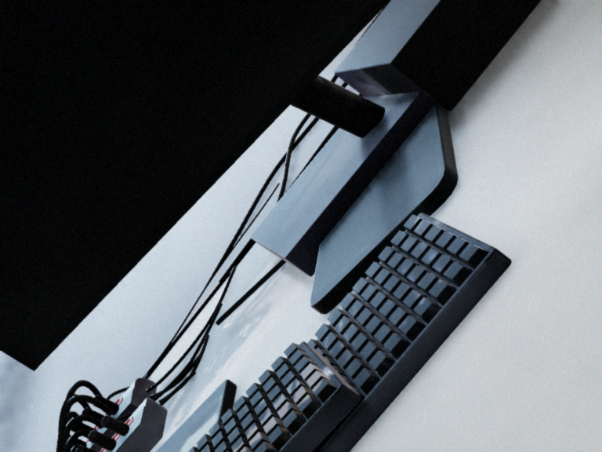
How far back from the lens is point <163, 122>, in metres? Answer: 0.987 m
How far back from the lens is point <289, 98>, in metres? Answer: 0.967 m
How far back from the lens is point <147, 325>, in metres? Answer: 1.472 m
How far back from the lens is the keyboard @ <310, 393>, in metres? Answer: 0.897 m
How far back from the lens is point <466, 164>, in metres? Answer: 1.023 m
How far back from the lens is point <190, 186>, in metres? Answer: 1.014 m
Compared with point <520, 442>, is point <414, 376> closer to the camera? Answer: no
The keyboard @ <310, 393> to point <289, 98>, how far, in metres? Answer: 0.201 m
